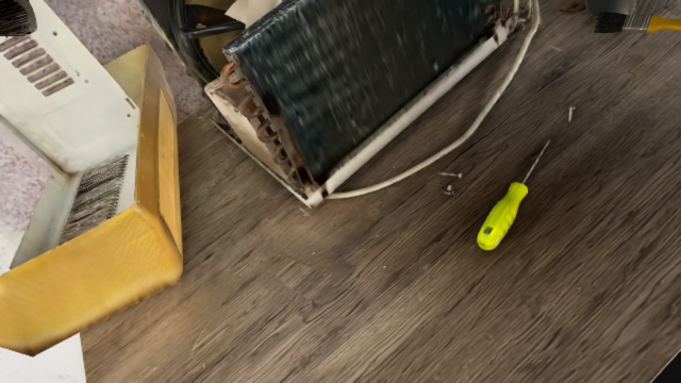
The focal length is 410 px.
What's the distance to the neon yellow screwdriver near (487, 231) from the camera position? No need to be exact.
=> 43 centimetres
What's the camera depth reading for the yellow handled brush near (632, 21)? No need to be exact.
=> 50 centimetres
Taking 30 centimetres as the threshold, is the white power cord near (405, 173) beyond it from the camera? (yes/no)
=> yes
